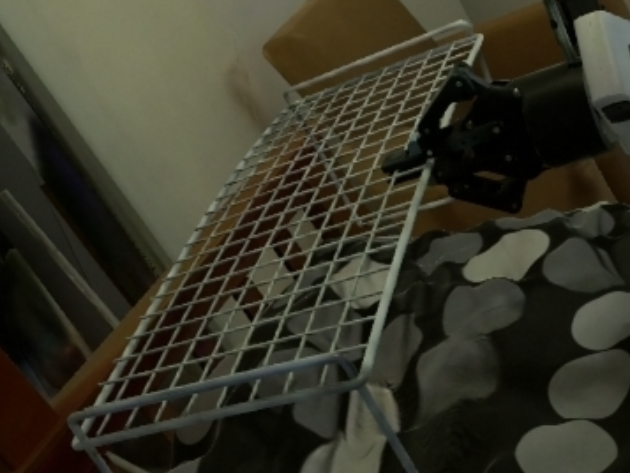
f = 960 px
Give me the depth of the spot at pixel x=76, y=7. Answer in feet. Depth: 6.7 feet.
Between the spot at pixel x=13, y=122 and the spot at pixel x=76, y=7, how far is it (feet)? I get 0.9 feet.
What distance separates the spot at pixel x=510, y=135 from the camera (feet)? I'd estimate 2.4 feet.
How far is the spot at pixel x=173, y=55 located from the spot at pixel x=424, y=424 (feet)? It's about 5.1 feet.
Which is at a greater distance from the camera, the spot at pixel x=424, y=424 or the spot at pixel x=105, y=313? The spot at pixel x=105, y=313 is farther.
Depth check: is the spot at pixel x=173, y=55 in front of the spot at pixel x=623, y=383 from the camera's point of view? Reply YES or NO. NO.
